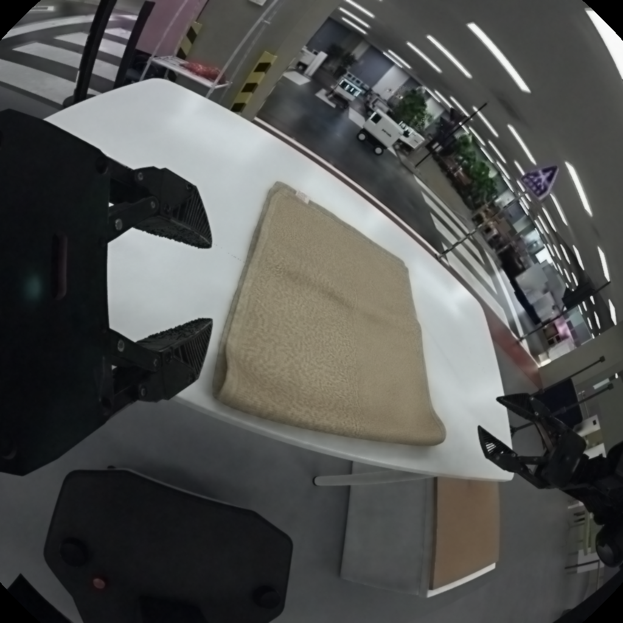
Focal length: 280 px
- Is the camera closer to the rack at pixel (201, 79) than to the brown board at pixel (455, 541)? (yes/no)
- No
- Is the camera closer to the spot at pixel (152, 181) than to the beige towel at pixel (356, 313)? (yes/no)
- Yes
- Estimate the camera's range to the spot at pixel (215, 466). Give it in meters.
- 0.862 meters
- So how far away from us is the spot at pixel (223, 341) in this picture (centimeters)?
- 26.9 centimeters
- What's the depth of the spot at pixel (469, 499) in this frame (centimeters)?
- 82.3 centimeters
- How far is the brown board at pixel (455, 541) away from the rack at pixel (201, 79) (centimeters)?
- 270.1 centimeters
